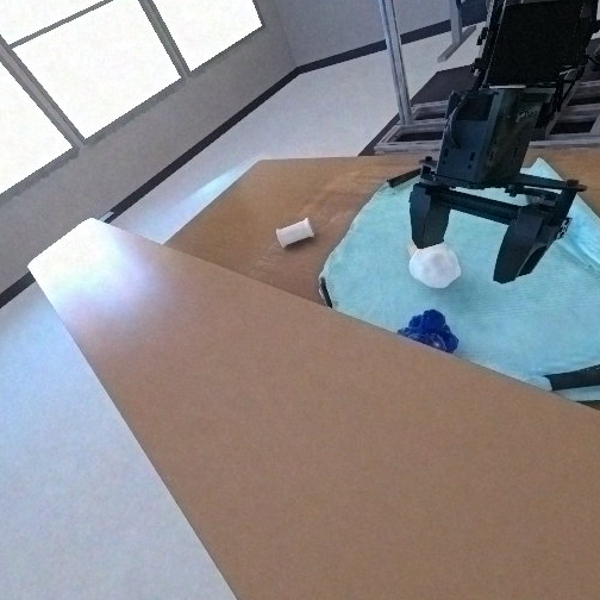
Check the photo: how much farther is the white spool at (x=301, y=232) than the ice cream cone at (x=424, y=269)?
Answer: Approximately 153 millimetres
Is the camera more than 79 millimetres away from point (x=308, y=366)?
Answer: Yes
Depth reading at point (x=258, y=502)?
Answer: Approximately 146 millimetres
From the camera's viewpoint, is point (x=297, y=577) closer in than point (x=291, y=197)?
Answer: Yes
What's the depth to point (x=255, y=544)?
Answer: Approximately 137 millimetres
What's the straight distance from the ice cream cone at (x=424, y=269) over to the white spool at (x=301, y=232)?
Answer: Approximately 204 millimetres
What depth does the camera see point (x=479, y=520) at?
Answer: Approximately 119 millimetres
